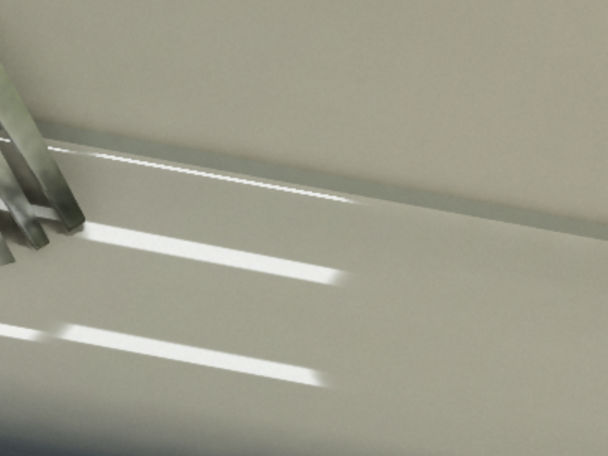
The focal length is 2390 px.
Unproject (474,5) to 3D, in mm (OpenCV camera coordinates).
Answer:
(29, -37, 403)

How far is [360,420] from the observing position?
368mm

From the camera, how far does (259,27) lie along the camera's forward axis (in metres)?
0.396

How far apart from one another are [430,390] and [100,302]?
5.3cm

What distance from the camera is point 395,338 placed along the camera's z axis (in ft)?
1.236

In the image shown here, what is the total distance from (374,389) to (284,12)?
0.068 m

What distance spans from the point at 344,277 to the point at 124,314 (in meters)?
0.036

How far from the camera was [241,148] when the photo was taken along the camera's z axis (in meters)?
0.388

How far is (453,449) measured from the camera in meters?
0.368

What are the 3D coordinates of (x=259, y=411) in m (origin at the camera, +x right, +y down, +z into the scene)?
(-0.007, 0.028, 0.366)

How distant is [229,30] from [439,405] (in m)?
0.073

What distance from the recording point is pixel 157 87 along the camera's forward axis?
39.0 centimetres

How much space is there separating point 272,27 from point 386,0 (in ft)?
0.066

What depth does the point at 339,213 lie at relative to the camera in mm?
386

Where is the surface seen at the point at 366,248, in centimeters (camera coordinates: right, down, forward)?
(1.0, 0.3, 38.4)

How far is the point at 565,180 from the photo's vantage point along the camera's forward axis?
0.393m

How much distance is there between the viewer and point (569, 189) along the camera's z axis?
0.393 meters

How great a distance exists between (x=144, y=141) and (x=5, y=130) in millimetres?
25
